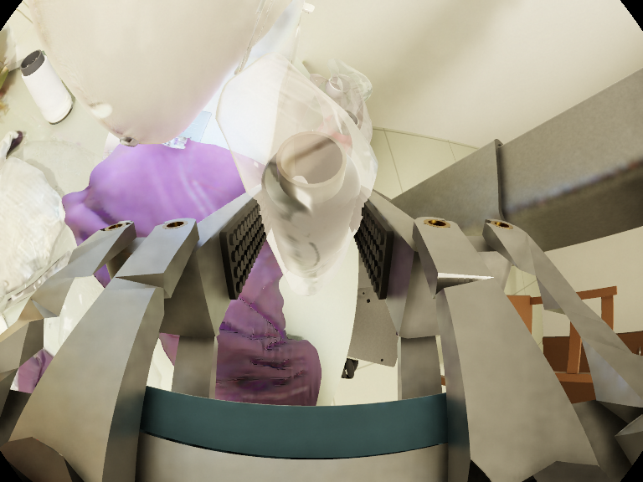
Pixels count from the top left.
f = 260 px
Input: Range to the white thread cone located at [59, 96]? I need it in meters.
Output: about 0.192 metres
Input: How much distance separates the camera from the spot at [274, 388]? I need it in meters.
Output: about 0.225 metres
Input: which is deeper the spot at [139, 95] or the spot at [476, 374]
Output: the spot at [139, 95]
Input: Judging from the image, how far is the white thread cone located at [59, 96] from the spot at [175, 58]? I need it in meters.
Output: about 0.348 metres
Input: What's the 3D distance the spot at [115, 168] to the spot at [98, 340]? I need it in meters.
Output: about 0.241 metres
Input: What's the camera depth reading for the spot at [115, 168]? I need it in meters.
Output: about 0.180 metres
